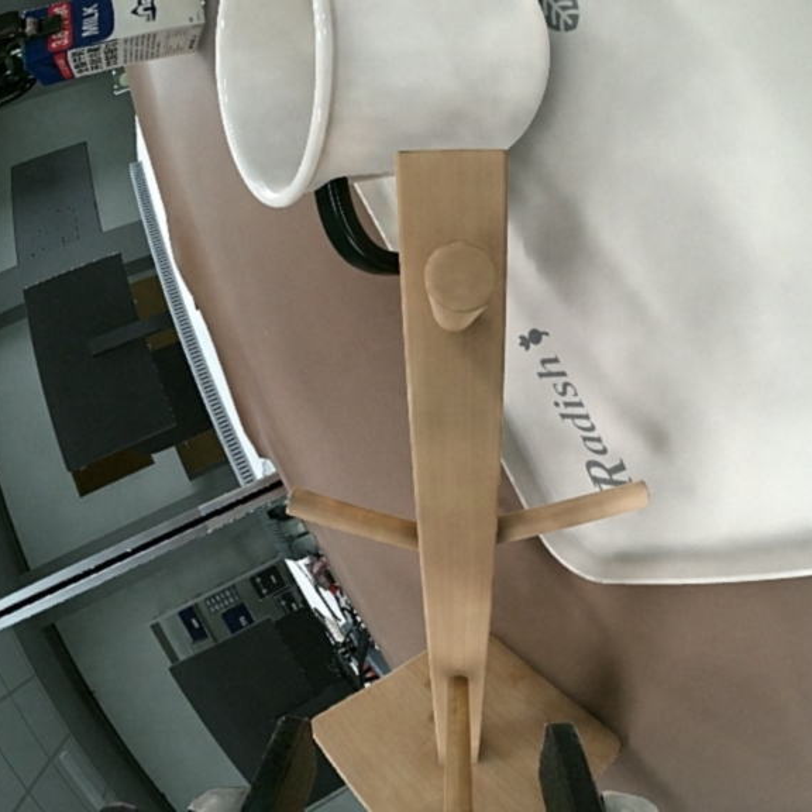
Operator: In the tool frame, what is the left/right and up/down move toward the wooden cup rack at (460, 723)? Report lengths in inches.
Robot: 0.4 in right, 1.5 in down
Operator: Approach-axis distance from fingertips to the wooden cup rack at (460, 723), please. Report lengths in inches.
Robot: 2.0 in
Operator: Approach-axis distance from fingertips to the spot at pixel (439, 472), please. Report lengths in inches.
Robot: 1.3 in
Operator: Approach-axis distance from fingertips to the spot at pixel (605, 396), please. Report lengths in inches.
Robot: 3.0 in
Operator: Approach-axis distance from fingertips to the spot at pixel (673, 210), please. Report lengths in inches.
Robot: 1.2 in
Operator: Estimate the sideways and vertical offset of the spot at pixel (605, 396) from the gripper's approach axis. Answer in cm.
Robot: 6.5 cm right, 8.8 cm up
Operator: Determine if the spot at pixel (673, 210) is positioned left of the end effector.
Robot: No
